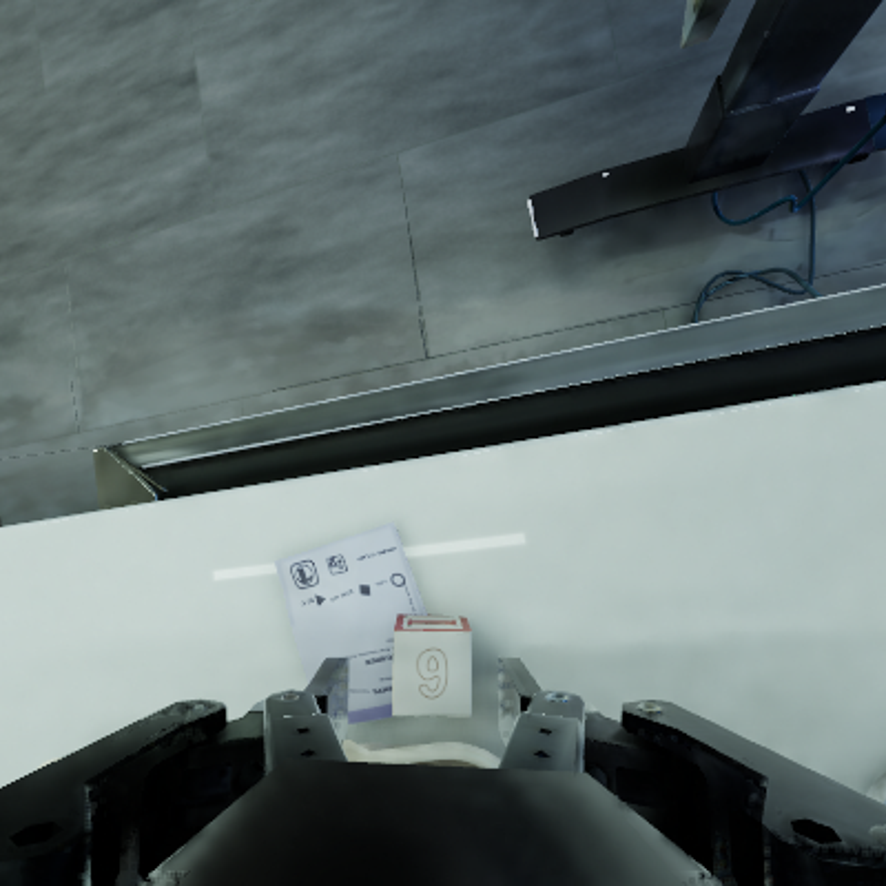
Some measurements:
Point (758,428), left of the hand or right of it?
For point (758,428), it's right.
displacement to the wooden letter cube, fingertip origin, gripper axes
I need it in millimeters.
Roughly 0 millimeters right, 4 millimeters up and 28 millimeters forward.
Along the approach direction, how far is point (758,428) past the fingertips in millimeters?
Still 16 millimeters.
